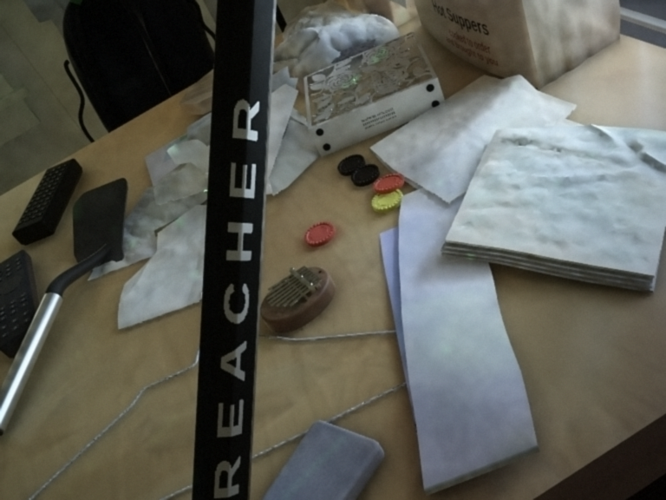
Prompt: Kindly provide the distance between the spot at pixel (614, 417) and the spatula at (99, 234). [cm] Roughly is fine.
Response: 63cm

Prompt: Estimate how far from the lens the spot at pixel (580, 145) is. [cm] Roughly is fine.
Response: 56cm

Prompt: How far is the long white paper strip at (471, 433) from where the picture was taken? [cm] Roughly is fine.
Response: 41cm

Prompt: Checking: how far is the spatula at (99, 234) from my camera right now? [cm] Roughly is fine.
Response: 80cm

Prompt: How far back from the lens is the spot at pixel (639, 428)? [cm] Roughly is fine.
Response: 39cm

